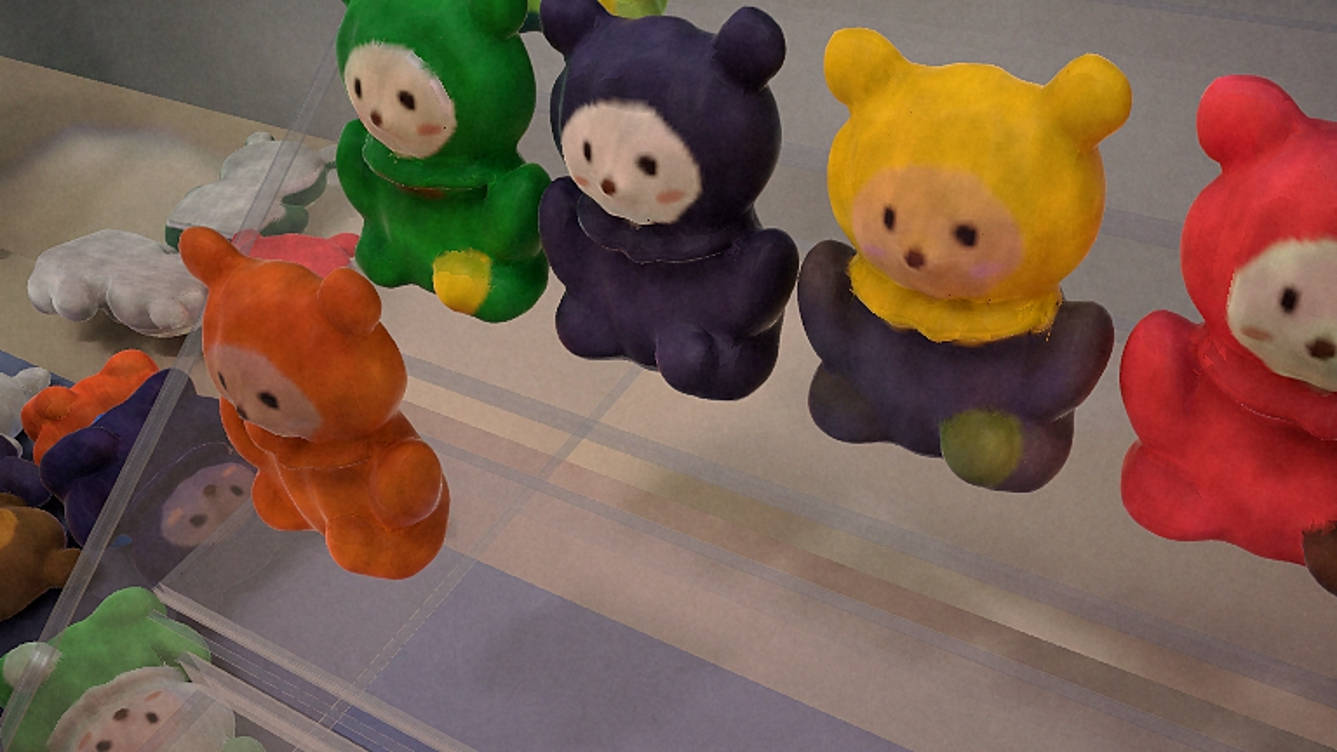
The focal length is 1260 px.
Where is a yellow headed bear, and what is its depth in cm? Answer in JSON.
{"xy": [987, 183], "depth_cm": 14.1}
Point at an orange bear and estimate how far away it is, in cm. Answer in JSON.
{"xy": [277, 352], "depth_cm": 17.3}
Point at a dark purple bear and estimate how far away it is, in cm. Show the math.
Pixel: (702, 147)
Opposite edges: (667, 382), (670, 15)
Size in pixels = √((670 − 667)² + (382 − 15)²) = 367 px
True size ≈ 5.0 cm
Depth = focal length × true size / size in pixels = 1260 × 5.0 / 367 = 17.2 cm
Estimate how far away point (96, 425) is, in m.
0.29
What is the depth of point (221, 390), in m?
0.18
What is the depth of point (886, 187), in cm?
14.7
